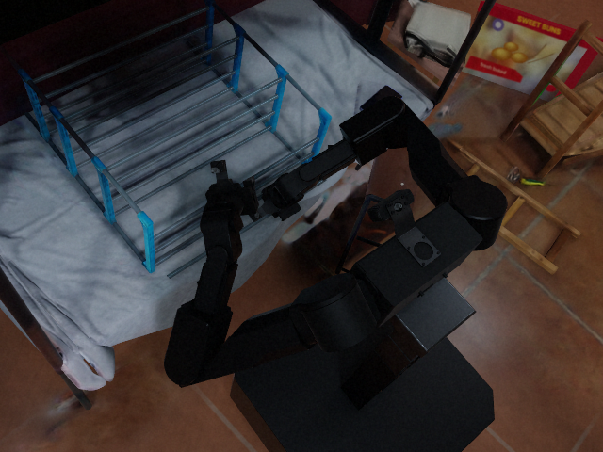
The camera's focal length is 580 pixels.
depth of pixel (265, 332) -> around 1.15 m
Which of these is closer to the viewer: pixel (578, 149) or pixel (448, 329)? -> pixel (448, 329)
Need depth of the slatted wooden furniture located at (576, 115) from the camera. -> around 2.55 m
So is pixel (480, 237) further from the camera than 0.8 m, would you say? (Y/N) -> Y
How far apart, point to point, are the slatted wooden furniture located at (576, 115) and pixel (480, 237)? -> around 1.68 m
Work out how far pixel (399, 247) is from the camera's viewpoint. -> around 1.15 m
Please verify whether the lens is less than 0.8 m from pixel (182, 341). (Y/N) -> N
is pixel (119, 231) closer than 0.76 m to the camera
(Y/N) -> N
